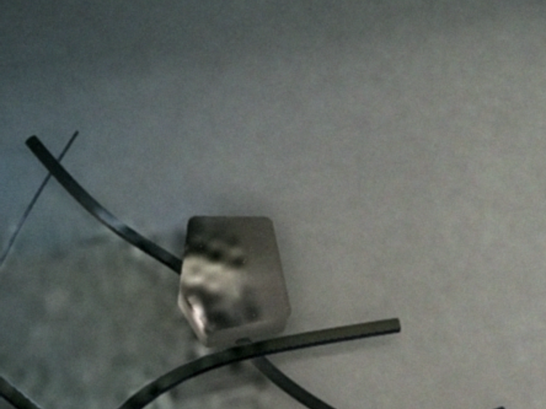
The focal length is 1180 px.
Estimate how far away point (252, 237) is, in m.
0.556
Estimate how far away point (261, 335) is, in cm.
55.8
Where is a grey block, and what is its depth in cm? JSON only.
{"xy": [223, 294], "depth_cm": 54.1}
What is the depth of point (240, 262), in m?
0.549
